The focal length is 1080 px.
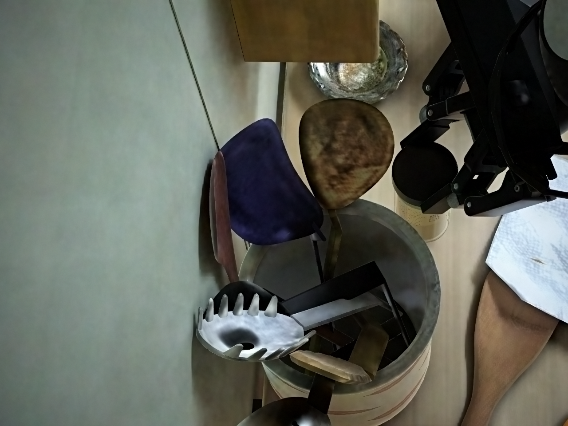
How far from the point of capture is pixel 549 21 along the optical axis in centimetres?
54.4

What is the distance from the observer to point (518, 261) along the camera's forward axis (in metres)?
0.901

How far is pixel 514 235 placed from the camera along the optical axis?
0.915 m

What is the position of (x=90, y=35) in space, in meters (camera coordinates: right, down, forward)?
(-0.072, -0.066, 0.400)

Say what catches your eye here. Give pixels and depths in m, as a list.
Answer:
- dark blue utensil [278,212]: 0.719 m
- black kitchen utensil [352,284]: 0.743 m
- reddish-brown spoon [218,239]: 0.664 m
- silver utensil [281,335]: 0.674 m

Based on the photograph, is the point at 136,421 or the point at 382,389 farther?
the point at 382,389

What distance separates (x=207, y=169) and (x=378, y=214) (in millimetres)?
156

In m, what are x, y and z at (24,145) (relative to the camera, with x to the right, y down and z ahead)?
(-0.080, -0.021, 0.333)

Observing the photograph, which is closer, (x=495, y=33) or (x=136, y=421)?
(x=136, y=421)

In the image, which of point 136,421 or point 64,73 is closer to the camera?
point 64,73

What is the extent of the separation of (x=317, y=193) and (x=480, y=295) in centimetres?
22.9

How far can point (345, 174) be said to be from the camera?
0.727 meters

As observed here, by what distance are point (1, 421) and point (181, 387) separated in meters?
0.275

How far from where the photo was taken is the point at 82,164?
395 millimetres

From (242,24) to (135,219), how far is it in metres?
0.299

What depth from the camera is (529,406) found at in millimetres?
870

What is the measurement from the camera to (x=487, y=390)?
2.848 feet

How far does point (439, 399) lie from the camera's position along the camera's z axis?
2.883ft
